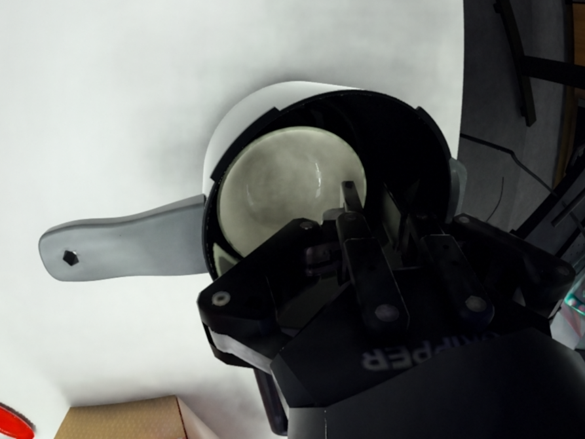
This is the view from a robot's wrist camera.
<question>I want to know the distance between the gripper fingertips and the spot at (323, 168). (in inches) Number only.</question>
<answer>1.3</answer>
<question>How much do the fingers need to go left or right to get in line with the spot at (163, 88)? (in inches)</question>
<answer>left by 4.4</answer>
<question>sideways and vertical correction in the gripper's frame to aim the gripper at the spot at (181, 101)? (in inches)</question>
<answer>left by 4.0; up by 2.1</answer>
